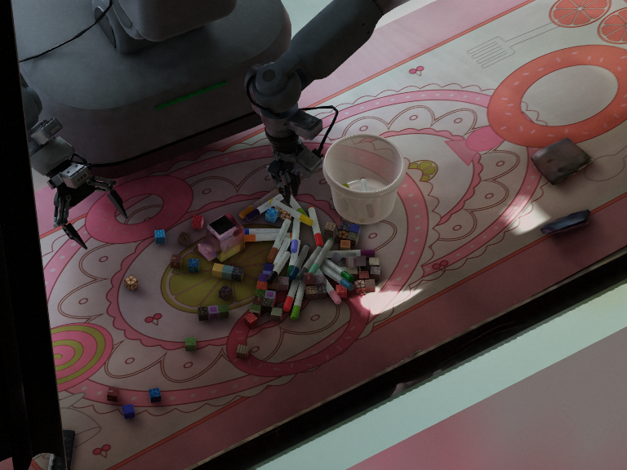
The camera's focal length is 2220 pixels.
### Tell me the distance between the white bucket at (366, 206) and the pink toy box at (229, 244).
~0.9 ft

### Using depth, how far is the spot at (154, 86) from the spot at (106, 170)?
~0.7 ft

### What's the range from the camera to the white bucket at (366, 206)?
~14.7 ft

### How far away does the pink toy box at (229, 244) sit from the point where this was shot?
~14.6 ft

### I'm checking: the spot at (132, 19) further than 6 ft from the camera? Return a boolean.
true

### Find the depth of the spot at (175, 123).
~14.8 ft

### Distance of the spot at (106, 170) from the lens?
~14.9 ft

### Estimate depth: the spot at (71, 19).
~14.9 ft

